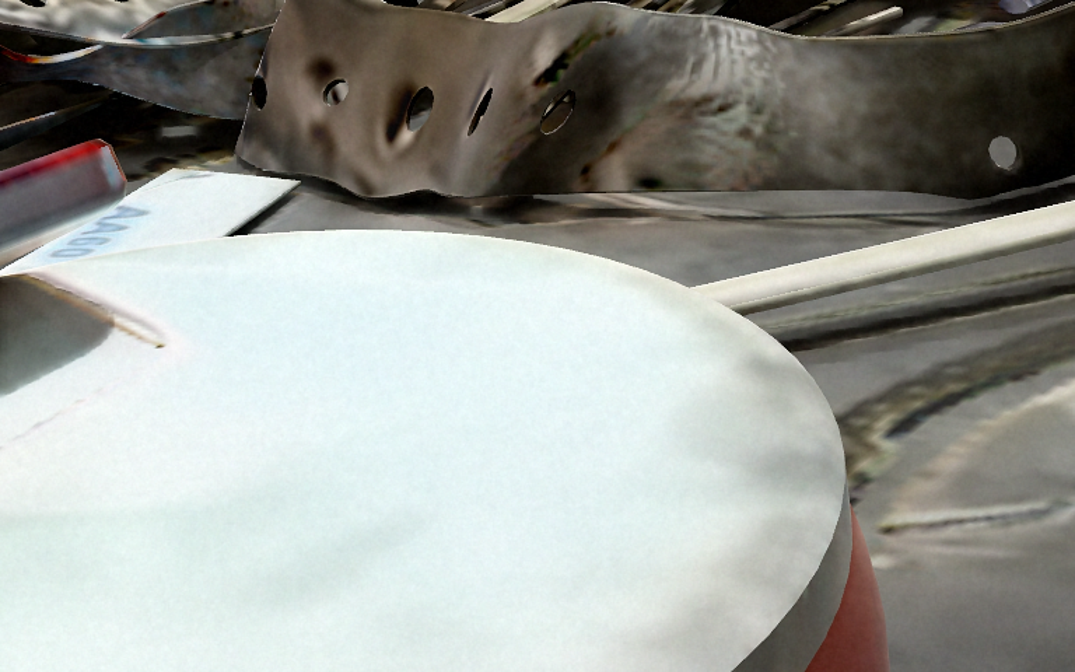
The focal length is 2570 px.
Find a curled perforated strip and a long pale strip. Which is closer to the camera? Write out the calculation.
Curled perforated strip: pixel (722, 76), depth ≈ 54.1 cm
Long pale strip: pixel (771, 289), depth ≈ 47.8 cm
Compare the depths: 47.8 < 54.1
Closer: long pale strip
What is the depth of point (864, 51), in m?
0.526
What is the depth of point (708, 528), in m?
0.286
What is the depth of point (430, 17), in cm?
58.1
